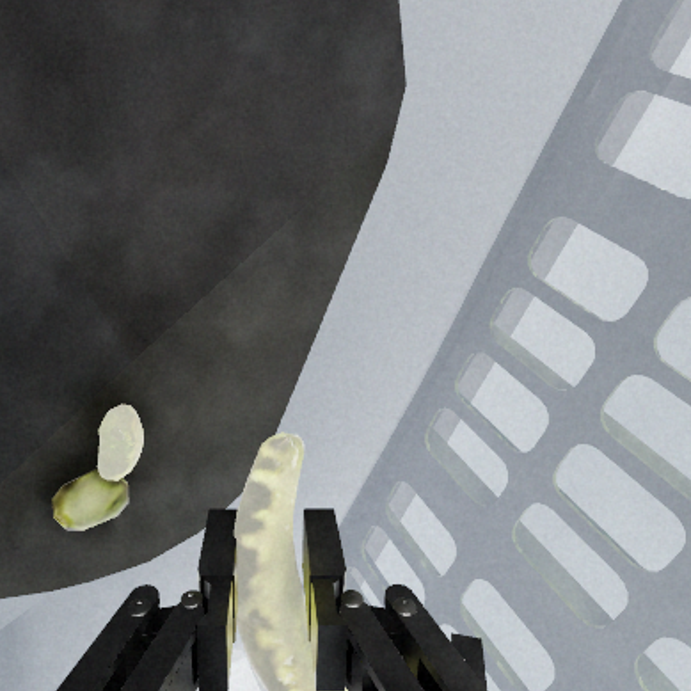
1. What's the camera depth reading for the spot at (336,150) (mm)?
Close to 170 mm.
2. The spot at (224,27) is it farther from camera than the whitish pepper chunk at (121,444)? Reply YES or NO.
NO
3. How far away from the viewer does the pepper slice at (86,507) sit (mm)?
Close to 185 mm.
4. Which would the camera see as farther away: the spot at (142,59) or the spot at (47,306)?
The spot at (47,306) lies farther out.
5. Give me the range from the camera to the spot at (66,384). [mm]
About 168 mm from the camera.
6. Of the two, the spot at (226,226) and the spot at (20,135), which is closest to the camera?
The closer one is the spot at (20,135).
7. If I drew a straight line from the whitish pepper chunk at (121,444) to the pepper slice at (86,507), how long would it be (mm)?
About 28 mm.
